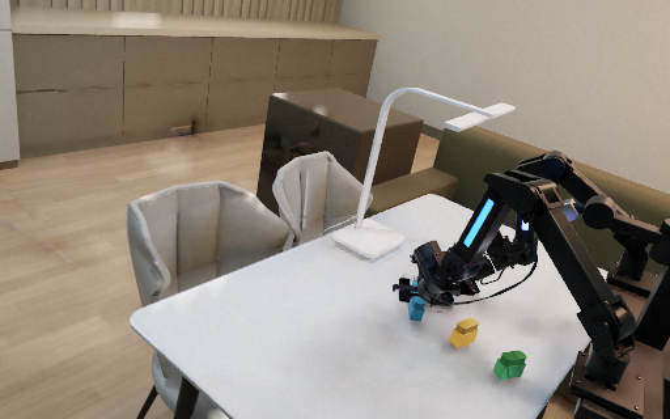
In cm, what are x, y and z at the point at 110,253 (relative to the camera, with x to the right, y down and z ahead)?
(-114.2, 22.3, 276.6)

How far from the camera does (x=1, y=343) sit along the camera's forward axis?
2.087 m

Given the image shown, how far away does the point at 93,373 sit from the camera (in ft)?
6.677

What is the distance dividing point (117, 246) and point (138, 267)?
5.041ft

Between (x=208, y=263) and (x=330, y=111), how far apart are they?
4.182 ft

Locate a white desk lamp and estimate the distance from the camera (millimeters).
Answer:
[369,237], 1748 millimeters

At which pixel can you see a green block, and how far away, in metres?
(516, 362), 1.254 metres

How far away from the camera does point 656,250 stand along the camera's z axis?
3.609 ft

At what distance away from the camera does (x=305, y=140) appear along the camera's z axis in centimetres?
274.7

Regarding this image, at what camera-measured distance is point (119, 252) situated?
2.791 metres

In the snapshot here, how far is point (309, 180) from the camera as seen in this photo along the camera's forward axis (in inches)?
77.72

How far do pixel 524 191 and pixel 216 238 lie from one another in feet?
3.303

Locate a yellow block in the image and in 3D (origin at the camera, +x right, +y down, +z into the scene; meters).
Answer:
(461, 331), at (0.309, 0.299, 1.329)

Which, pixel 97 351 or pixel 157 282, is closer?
pixel 157 282

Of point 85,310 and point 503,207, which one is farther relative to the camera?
point 85,310

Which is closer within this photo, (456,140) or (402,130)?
(402,130)

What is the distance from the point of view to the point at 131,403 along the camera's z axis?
1.942 metres

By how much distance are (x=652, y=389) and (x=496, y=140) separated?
6.688 feet

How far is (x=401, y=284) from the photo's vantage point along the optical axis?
1.340 metres

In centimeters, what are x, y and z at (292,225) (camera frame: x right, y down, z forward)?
(-13.3, 5.1, 170.6)
